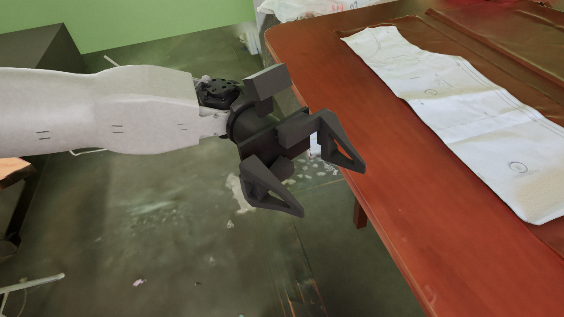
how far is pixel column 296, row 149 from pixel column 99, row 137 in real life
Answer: About 24.3 centimeters.
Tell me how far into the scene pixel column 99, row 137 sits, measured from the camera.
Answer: About 40.0 centimeters.
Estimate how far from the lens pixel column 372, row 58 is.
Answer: About 80.9 centimeters.
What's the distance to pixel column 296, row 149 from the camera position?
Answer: About 42.5 centimeters.
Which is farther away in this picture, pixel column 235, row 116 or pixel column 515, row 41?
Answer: Pixel column 515, row 41.
